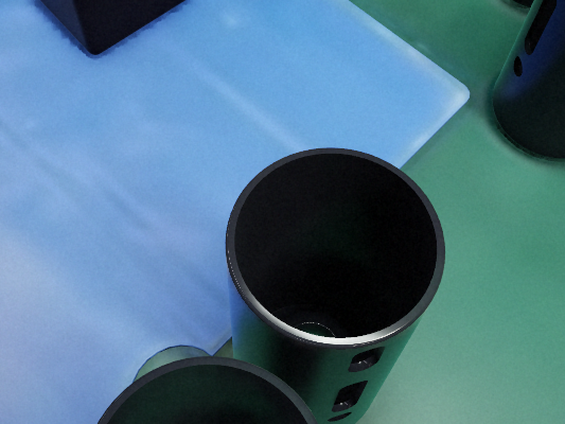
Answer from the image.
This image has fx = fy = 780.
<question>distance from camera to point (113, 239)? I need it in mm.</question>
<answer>303 millimeters from the camera.</answer>
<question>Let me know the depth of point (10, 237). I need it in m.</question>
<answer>That's 0.301 meters.</answer>
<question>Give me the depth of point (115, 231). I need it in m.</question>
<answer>The depth is 0.304 meters.</answer>
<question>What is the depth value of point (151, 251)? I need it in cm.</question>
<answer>About 30.1 centimeters.</answer>
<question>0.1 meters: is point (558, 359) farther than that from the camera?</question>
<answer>yes</answer>
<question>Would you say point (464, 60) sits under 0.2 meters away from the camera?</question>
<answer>no</answer>
